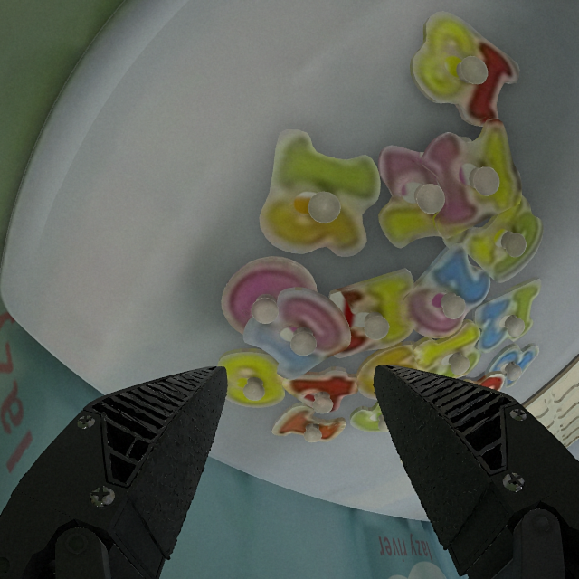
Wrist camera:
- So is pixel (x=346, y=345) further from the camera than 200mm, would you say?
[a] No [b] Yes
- [a]
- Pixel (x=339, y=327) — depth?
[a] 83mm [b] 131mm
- [b]
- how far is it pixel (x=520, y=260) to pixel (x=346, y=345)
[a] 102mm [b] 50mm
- [a]
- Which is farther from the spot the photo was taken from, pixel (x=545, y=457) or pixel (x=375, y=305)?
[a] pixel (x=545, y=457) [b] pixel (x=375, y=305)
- [b]
